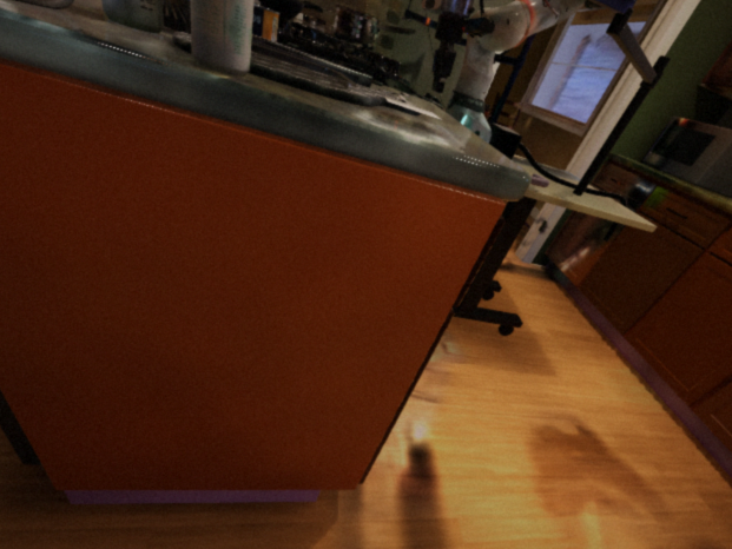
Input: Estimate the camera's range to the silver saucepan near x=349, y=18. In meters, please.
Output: It's 1.178 meters away.
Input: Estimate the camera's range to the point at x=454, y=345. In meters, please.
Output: It's 1.495 meters away.
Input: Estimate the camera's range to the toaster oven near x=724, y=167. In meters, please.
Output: It's 1.632 meters away.
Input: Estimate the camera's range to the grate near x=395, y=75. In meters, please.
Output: It's 0.863 meters away.
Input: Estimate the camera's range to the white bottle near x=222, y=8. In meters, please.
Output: It's 0.307 meters away.
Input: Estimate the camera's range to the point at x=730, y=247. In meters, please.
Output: It's 1.324 meters away.
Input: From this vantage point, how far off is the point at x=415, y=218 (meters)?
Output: 0.387 meters from the camera.
